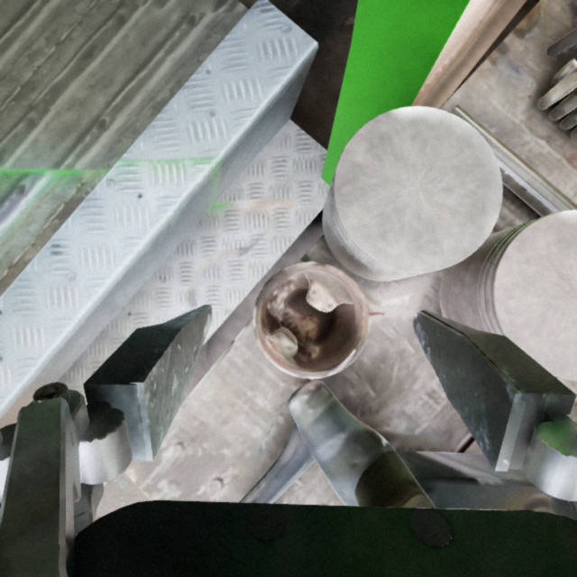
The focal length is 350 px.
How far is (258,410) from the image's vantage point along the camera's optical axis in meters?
0.219

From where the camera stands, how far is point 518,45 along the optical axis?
226mm

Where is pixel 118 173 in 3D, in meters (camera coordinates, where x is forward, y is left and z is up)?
(0.338, 0.163, 0.110)

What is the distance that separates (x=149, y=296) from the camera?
1.772 feet

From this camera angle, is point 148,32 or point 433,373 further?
point 148,32

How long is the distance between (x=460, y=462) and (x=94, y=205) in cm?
35.7

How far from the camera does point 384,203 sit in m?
0.159

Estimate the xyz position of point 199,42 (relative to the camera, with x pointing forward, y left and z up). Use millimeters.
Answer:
(369, 93, 257)

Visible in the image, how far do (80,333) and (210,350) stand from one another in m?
0.241

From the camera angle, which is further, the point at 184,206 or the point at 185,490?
the point at 184,206

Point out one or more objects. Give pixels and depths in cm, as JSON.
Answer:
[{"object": "small piston", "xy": [300, 311], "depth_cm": 21.4}]

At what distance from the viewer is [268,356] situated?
168mm

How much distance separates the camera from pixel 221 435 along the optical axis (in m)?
0.218

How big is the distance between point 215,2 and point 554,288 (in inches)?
16.44

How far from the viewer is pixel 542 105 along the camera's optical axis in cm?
21.4

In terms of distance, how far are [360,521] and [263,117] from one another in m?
0.381

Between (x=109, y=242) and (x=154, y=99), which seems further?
(x=154, y=99)

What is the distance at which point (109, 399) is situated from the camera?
73 millimetres
